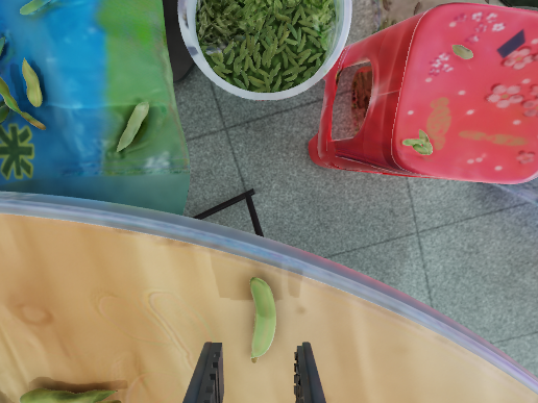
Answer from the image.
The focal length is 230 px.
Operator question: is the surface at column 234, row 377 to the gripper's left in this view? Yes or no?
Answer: yes
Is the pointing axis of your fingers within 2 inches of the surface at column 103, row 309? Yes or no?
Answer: no
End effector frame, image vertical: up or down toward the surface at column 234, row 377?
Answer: down
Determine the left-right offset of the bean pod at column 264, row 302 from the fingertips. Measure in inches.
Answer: right 0.1 inches
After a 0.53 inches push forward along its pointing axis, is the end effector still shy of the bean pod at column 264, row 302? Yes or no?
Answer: yes
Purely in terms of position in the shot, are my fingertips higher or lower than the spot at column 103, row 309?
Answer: lower
